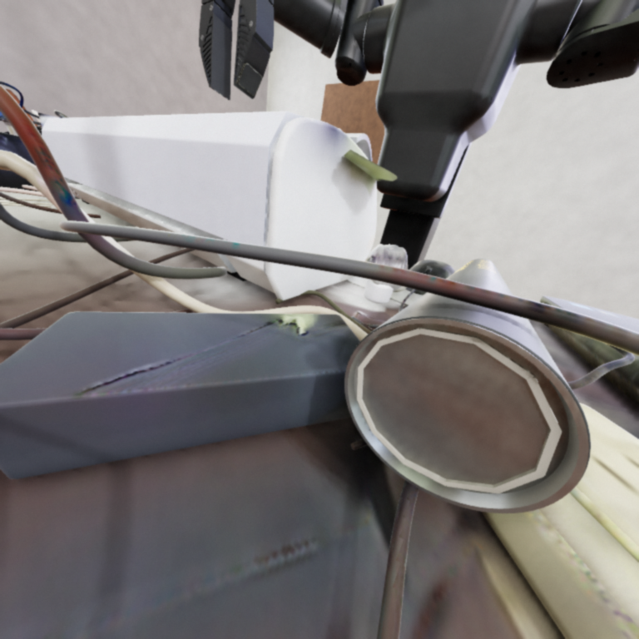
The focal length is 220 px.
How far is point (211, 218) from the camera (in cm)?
17.7
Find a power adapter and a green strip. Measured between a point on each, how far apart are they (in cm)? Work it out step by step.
Power adapter: at (261, 365), depth ~ 7.4 cm
Green strip: at (369, 165), depth ~ 17.6 cm
Offset across the image ~ 15.3 cm
Depth offset = 17.6 - 7.4 = 10.2 cm
Total distance = sqrt(offset across the image**2 + depth offset**2) = sqrt(15.3**2 + 10.2**2) = 18.4 cm
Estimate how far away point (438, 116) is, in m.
0.461
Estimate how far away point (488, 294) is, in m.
0.048
